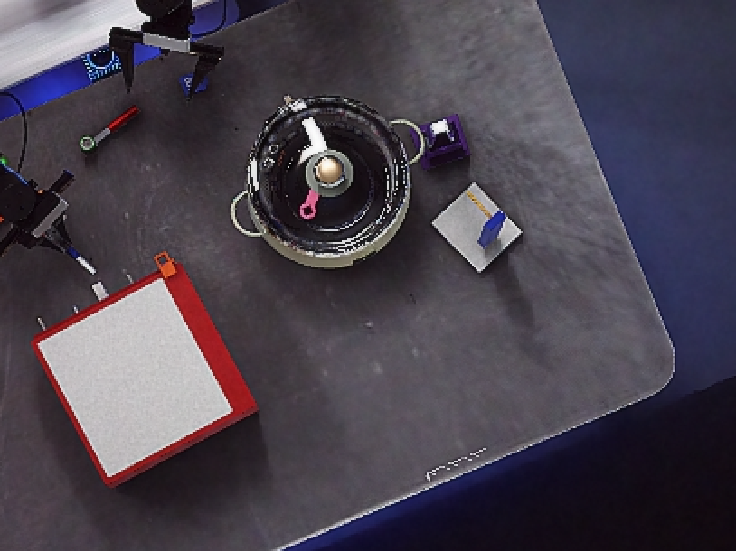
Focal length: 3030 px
> Could a parallel gripper set to 20 centimeters close around the stand? Answer in JSON.
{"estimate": true}
> Edge to edge, how wide is the chest? In cm, please. Answer in JSON.
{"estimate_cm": 25}
> How wide does the clear glass lid at <322, 197> measure? In cm, please. Answer in JSON.
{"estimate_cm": 24}
> how far the chest at <158, 347> from the stand at <483, 233>
In cm, please. Answer in JSON.
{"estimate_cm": 51}
> In this picture, how far from the camera is the chest? In cm, please. Answer in JSON.
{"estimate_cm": 446}
